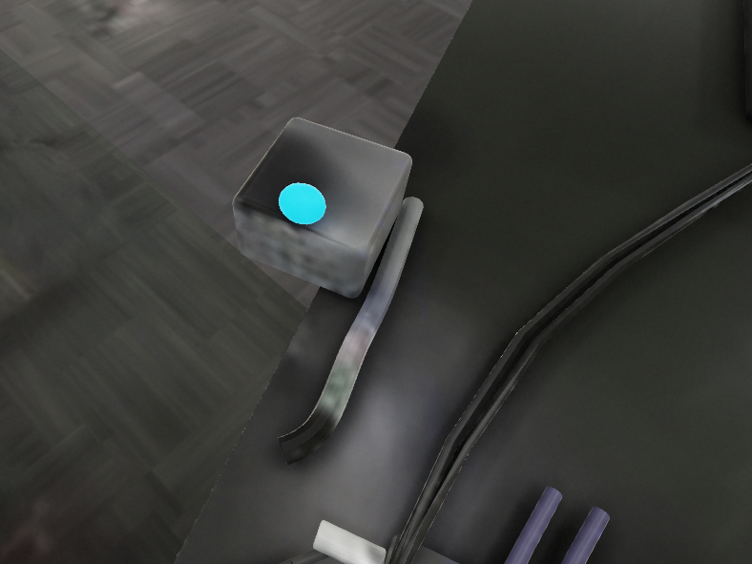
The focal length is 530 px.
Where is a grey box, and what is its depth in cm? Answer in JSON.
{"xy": [333, 195], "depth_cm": 24.8}
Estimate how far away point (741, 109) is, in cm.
36.7
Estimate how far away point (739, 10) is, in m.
0.44
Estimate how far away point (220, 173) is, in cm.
133.4
